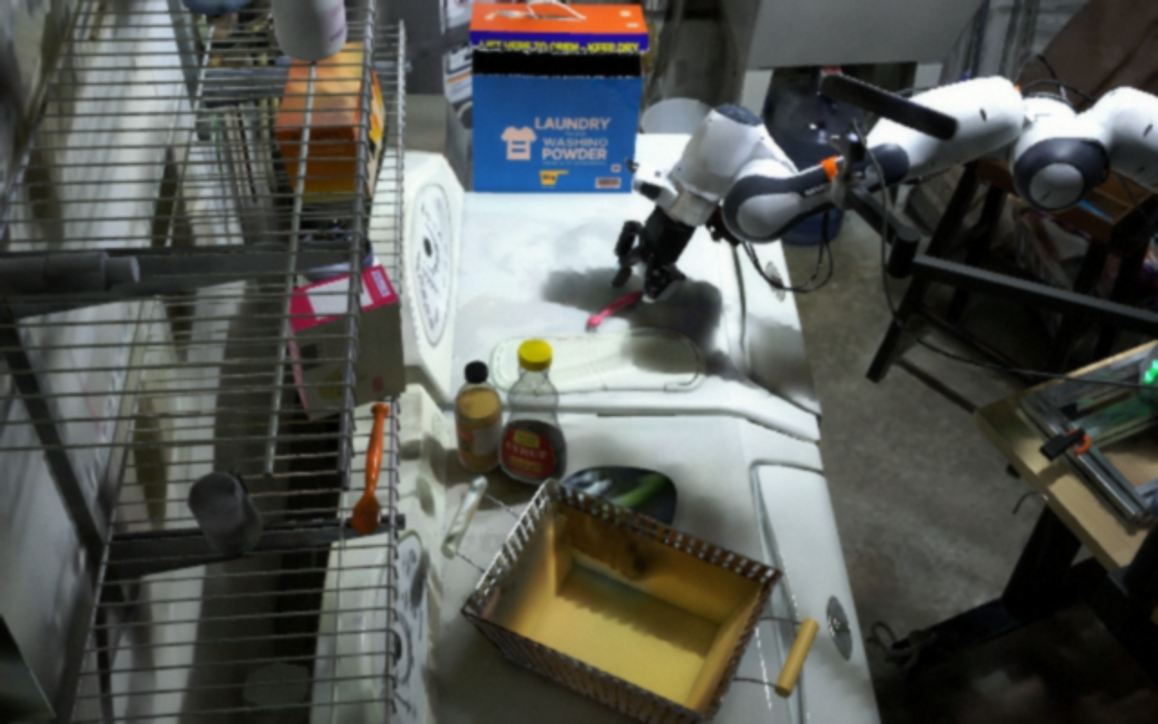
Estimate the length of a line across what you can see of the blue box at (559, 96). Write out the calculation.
Real span ≈ 27.1 cm
Opposite edges: (472, 96), (640, 96)
Apparent span = 640 - 472 = 168 px
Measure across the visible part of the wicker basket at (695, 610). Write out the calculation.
Real span ≈ 44.5 cm
Opposite edges: (445, 538), (797, 680)
Apparent span = √((797 - 445)² + (680 - 538)²) = 380 px
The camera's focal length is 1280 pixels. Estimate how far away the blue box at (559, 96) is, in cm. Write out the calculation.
Depth = focal length × real span / apparent span = 1280 × 27.1 / 168 = 206.5 cm
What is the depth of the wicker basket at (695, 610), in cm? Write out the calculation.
Depth = focal length × real span / apparent span = 1280 × 44.5 / 380 = 149.9 cm
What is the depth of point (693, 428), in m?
1.864
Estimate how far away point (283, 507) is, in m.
2.691
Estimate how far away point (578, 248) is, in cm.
212.6
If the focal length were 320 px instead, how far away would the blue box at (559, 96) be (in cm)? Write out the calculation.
Depth = focal length × real span / apparent span = 320 × 27.1 / 168 = 51.6 cm
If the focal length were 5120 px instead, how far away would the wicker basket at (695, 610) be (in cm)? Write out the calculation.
Depth = focal length × real span / apparent span = 5120 × 44.5 / 380 = 599.6 cm
